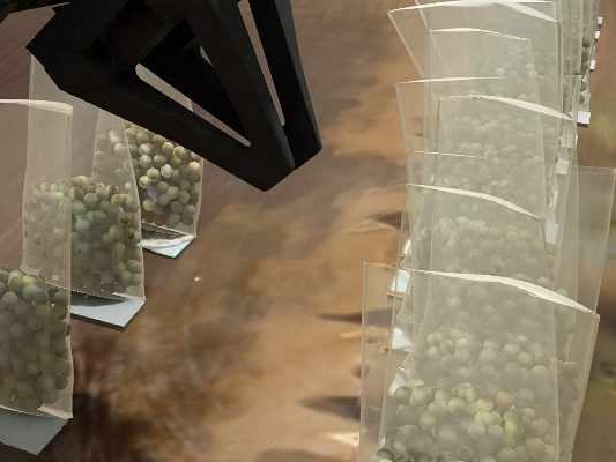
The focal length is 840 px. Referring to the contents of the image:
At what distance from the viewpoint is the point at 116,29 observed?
0.858 ft

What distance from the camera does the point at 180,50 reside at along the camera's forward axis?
0.303 metres

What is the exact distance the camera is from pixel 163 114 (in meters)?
0.271

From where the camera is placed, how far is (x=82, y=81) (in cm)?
26.7

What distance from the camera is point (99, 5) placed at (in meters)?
0.253

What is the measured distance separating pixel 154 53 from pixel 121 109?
0.144 ft

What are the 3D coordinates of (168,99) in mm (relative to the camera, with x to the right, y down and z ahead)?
(-46, -43, 277)

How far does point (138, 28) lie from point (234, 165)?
0.052 meters

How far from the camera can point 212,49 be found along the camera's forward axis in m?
0.254

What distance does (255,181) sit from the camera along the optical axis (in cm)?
27.6

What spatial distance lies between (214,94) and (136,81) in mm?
33

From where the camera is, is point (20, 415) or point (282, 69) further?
point (20, 415)

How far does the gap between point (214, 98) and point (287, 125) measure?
0.097ft

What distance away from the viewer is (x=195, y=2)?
0.805 ft

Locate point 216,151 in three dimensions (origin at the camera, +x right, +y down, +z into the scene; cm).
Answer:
(-3.0, -2.6, 27.5)

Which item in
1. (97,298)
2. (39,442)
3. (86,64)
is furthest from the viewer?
(97,298)

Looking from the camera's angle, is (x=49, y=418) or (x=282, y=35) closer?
(x=282, y=35)
